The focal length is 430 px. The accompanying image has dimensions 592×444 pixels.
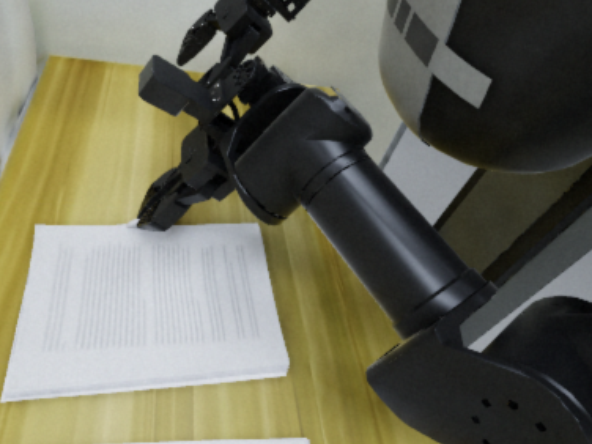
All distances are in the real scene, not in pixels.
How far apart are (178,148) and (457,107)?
49.4cm

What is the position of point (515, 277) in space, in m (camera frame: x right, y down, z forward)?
(0.285, 0.071, 0.611)

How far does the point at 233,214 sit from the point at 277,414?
285mm

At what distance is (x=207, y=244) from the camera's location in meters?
0.596

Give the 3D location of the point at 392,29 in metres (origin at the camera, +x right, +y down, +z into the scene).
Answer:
(0.087, -0.178, 0.399)

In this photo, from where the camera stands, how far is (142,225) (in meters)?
0.550

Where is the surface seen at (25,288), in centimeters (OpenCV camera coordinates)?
(-32.3, 7.9, 49.4)

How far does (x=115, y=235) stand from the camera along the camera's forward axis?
1.856ft

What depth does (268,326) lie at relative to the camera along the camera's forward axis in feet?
1.787

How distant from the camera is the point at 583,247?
575 mm

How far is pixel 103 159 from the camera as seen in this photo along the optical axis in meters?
0.655

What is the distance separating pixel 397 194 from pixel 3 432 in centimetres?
43.2

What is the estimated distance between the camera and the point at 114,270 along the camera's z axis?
0.534 m

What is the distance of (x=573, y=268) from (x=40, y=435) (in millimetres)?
2031

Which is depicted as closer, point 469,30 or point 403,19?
point 469,30

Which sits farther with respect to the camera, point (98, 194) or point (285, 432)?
point (98, 194)

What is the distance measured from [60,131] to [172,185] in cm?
27.6

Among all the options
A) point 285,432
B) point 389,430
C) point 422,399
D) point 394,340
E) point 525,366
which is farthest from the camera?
point 394,340

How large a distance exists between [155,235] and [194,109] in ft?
0.723

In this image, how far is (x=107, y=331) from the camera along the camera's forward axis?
1.592 ft

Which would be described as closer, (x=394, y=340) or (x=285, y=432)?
(x=285, y=432)

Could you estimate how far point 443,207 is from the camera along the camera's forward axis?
77.02 inches

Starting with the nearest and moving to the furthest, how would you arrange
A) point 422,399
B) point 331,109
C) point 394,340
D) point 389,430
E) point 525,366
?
point 525,366 < point 422,399 < point 331,109 < point 389,430 < point 394,340
